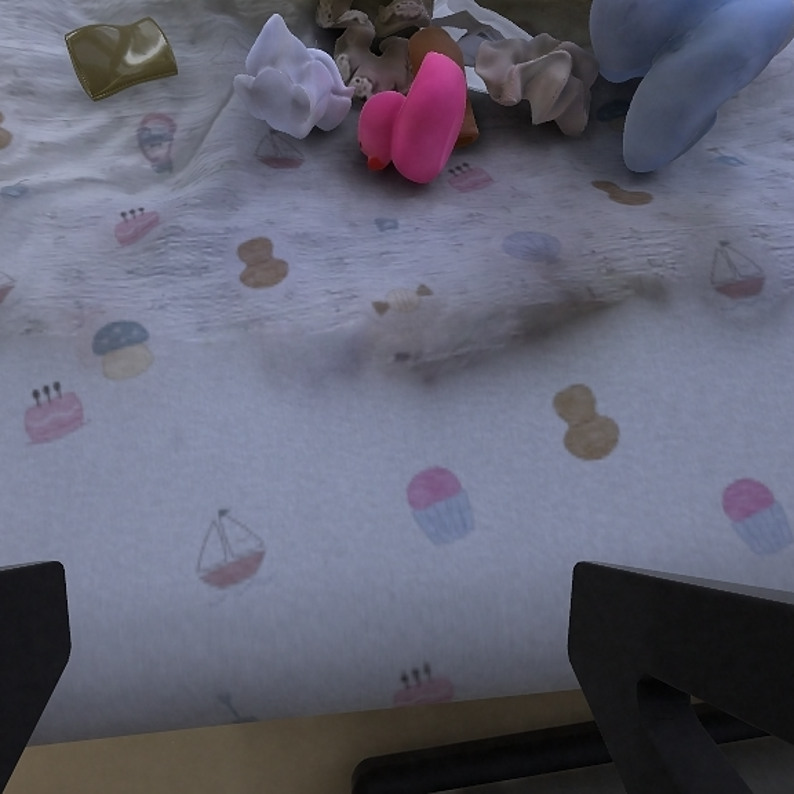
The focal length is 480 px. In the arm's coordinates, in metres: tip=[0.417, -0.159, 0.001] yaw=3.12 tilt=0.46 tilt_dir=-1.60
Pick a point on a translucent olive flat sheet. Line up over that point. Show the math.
Translucent olive flat sheet: at (137, 58)
Going straight down, the gripper lands at: (327, 575)
Gap right in the picture ≈ -0.097 m
Gap up in the picture ≈ 0.239 m
Picture right, in the arm's axes = (cos(yaw), sin(yaw)) = (cos(3.12), sin(3.12)) = (-1.000, 0.022)
Picture up, in the arm's axes = (-sin(yaw), cos(yaw)) = (-0.022, -1.000)
Move = gap right * picture right + gap up * picture up = -0.097 * (-1.000, 0.022) + 0.239 * (-0.022, -1.000) = (0.092, -0.241) m
Goal = tip + move = (0.417, -0.159) + (0.092, -0.241) = (0.509, -0.400) m
Distance to move = sqrt(0.092^2 + (-0.241)^2) = 0.258 m
Already lined up (within 0.02 m)? 0.258 >= 0.02, so no
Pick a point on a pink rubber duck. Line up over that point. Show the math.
Pink rubber duck: at (423, 135)
Going straight down, the gripper lands at: (327, 575)
Gap right in the picture ≈ 0.038 m
Gap up in the picture ≈ 0.174 m
Picture right, in the arm's axes = (cos(yaw), sin(yaw)) = (cos(3.12), sin(3.12)) = (-1.000, 0.022)
Picture up, in the arm's axes = (-sin(yaw), cos(yaw)) = (-0.022, -1.000)
Move = gap right * picture right + gap up * picture up = 0.038 * (-1.000, 0.022) + 0.174 * (-0.022, -1.000) = (-0.042, -0.173) m
Goal = tip + move = (0.417, -0.159) + (-0.042, -0.173) = (0.375, -0.332) m
Distance to move = sqrt((-0.042)^2 + (-0.173)^2) = 0.178 m
Already lined up (within 0.02 m)? 0.178 >= 0.02, so no
